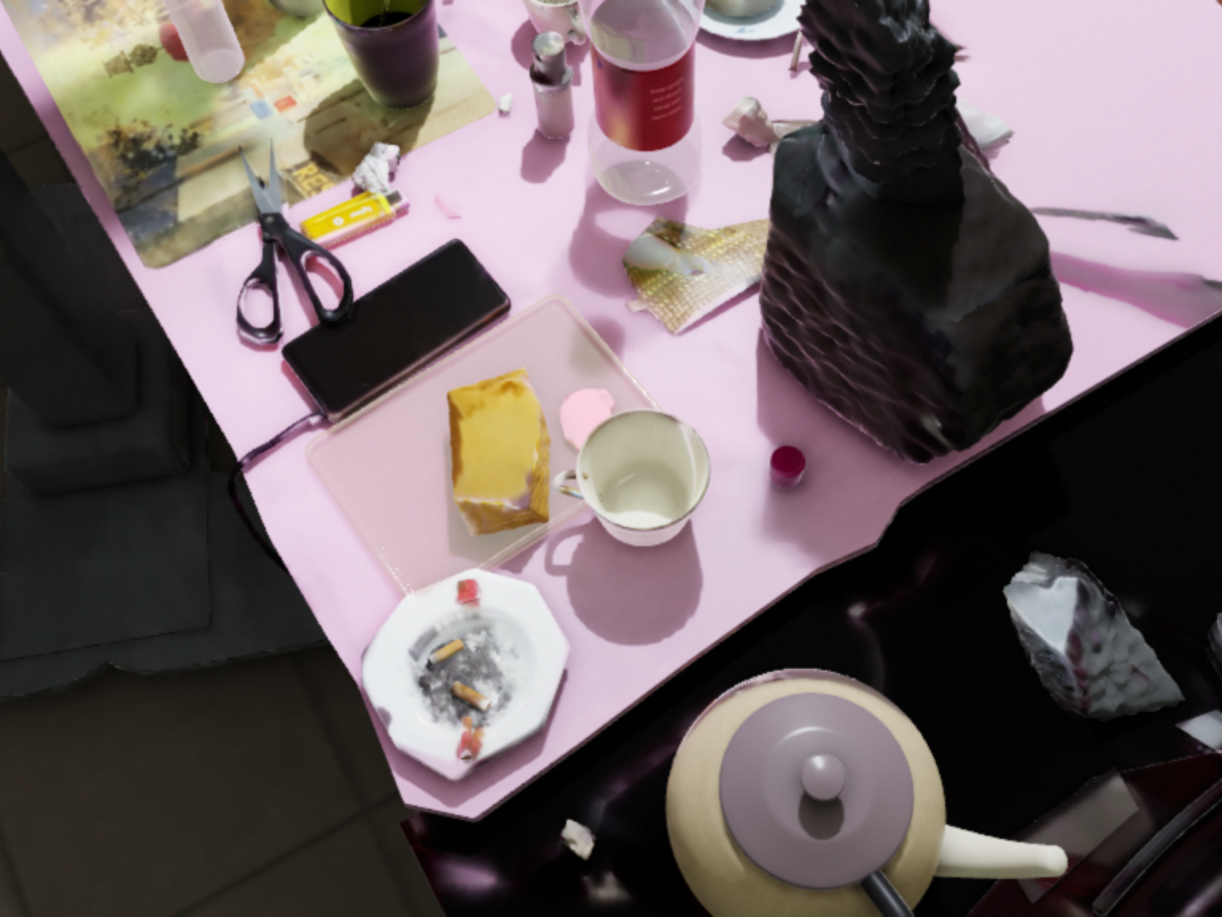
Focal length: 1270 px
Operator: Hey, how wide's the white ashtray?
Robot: Something like 131 millimetres.
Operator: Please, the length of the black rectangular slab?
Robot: Somewhere around 165 millimetres.
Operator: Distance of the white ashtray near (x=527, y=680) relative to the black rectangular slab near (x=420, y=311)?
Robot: Looks like 303 millimetres.
